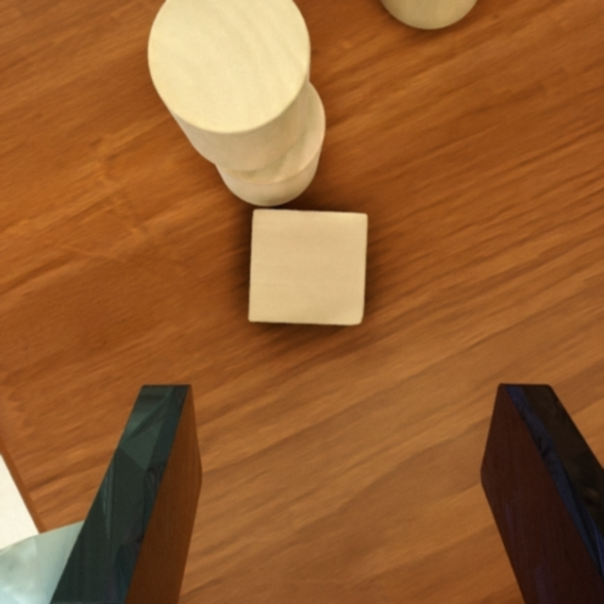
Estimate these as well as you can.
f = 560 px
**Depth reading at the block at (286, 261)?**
Roughly 14.4cm

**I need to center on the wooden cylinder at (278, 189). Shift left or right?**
Left

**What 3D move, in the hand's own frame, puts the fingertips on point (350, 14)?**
Right by 0.7cm; up by 5.8cm; forward by 10.6cm

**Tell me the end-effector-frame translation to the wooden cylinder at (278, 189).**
Left by 1.2cm; up by 2.1cm; forward by 6.0cm

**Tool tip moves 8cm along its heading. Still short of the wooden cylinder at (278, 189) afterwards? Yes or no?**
No

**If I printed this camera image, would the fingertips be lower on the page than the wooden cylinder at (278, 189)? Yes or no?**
Yes

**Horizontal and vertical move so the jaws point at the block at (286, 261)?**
Left by 1.1cm; up by 0.2cm

